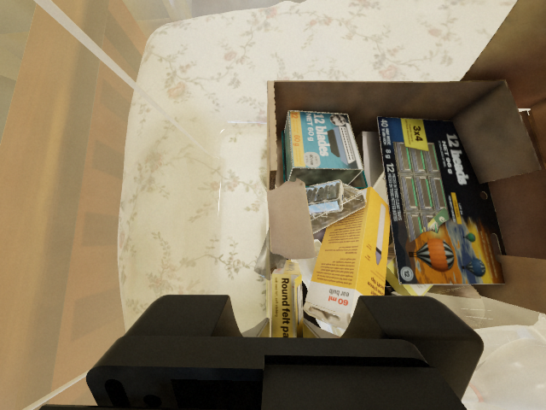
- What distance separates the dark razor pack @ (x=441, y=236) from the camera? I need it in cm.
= 18.7
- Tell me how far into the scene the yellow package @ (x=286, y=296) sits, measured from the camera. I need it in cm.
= 12.8
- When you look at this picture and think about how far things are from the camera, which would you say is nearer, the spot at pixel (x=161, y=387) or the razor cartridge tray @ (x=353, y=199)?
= spot at pixel (x=161, y=387)
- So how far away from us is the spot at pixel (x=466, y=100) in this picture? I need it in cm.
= 19.4
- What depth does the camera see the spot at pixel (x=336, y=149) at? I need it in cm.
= 19.0
